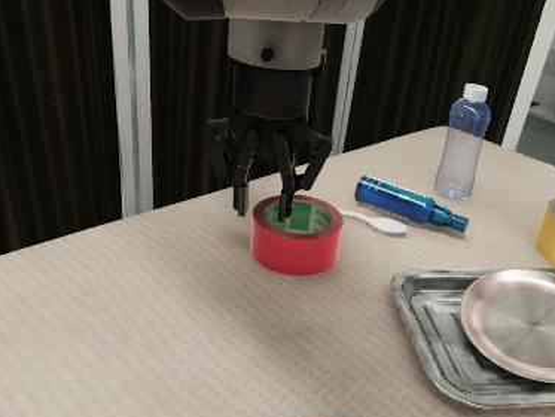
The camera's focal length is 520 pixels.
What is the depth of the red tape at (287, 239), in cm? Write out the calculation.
True size ≈ 9.6 cm
Opposite edges: (251, 232), (340, 238)
Size in the image = sqrt((340 - 251)^2 + (238 - 232)^2) = 89 px
Distance from the camera = focal length * true size / size in the image = 520 * 9.6 / 89 = 56.1 cm
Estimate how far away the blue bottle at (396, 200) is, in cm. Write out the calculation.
True size ≈ 10.6 cm
Opposite edges: (355, 186), (430, 212)
Size in the image = sqrt((430 - 355)^2 + (212 - 186)^2) = 79 px
Distance from the camera = focal length * true size / size in the image = 520 * 10.6 / 79 = 69.8 cm
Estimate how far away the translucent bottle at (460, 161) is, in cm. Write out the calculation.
True size ≈ 14.3 cm
Opposite edges: (452, 199), (473, 101)
Size in the image = sqrt((473 - 452)^2 + (199 - 101)^2) = 100 px
Distance from the camera = focal length * true size / size in the image = 520 * 14.3 / 100 = 74.4 cm
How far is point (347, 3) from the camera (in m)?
0.373
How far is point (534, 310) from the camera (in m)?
0.522
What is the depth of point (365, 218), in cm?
67.9
